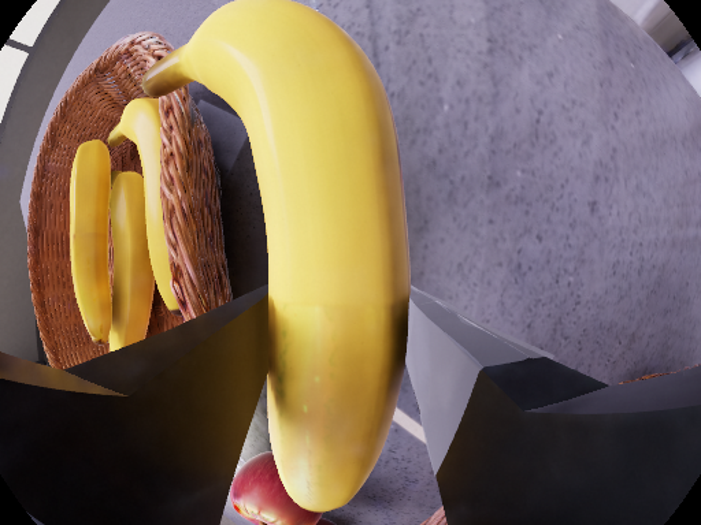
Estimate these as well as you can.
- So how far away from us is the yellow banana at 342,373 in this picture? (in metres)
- 0.059 m
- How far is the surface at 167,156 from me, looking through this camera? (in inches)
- 4.3 in
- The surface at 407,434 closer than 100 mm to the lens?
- No
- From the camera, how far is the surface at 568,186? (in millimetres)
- 147 mm
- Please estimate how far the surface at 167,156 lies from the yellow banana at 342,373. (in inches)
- 4.9 in
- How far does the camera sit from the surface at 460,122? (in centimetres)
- 15.9 cm
